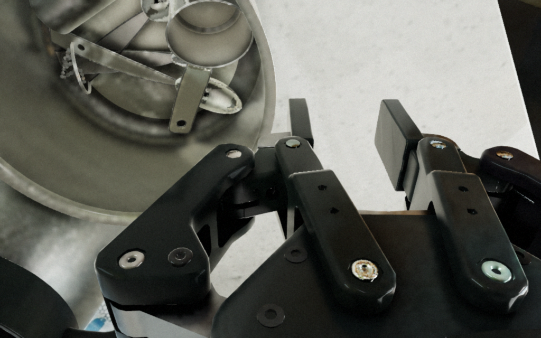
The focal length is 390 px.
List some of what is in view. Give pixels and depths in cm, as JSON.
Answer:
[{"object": "measuring spoons", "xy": [84, 60], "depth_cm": 28.5}]

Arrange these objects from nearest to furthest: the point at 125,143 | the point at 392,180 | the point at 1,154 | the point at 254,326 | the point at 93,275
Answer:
the point at 254,326 → the point at 392,180 → the point at 1,154 → the point at 93,275 → the point at 125,143

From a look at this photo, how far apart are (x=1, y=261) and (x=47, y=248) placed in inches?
1.02

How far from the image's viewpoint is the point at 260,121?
0.215 m

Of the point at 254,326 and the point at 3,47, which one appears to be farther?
the point at 3,47

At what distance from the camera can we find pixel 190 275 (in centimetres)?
7.9

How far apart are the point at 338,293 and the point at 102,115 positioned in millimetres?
284

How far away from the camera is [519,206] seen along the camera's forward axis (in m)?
0.122

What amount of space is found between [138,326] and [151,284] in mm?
13

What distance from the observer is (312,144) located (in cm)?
13.2

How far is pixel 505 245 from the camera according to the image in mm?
81

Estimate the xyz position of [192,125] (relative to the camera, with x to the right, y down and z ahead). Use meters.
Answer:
(-0.063, -0.035, 0.318)

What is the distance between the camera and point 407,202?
13.6cm

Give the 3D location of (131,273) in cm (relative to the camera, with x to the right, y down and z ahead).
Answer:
(-2.8, 2.1, 7.9)

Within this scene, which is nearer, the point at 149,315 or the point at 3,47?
the point at 149,315

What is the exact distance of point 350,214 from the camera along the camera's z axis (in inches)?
3.47

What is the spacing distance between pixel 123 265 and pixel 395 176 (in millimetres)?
101

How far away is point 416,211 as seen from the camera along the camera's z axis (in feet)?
0.334
